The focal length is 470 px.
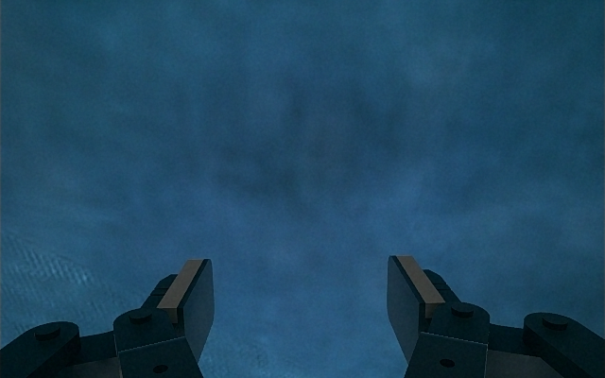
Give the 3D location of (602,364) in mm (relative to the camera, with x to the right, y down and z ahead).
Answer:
(56, 33, 88)

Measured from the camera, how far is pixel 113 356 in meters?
0.101

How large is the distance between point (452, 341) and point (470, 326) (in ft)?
0.058

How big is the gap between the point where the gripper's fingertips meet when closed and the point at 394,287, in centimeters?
3.0

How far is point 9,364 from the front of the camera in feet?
0.297

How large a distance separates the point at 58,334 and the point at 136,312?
1.6 cm

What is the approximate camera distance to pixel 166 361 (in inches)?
3.22

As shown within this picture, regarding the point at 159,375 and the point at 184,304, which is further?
the point at 184,304

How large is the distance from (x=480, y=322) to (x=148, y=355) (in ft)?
0.228

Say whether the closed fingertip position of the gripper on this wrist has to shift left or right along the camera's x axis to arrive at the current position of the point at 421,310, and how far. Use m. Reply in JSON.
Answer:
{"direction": "right", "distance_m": 0.030}

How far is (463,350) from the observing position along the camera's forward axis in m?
0.084

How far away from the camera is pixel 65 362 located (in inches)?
3.84

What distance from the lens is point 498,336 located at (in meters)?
0.107

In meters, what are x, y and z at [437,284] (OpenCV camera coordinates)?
(0.039, 0.028, 0.136)

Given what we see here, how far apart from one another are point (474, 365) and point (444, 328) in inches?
0.87

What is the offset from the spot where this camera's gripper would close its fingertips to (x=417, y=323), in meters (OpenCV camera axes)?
(0.029, 0.002, -0.034)

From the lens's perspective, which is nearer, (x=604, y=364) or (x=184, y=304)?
(x=604, y=364)

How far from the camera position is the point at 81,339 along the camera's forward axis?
0.356ft

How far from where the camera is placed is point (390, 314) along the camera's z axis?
150 mm

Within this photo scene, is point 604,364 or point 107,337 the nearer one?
point 604,364

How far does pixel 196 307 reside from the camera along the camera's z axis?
129 millimetres

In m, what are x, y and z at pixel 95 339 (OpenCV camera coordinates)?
(-0.048, 0.035, 0.108)

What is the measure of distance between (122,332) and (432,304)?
7.2 cm

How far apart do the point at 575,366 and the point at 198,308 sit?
92 millimetres
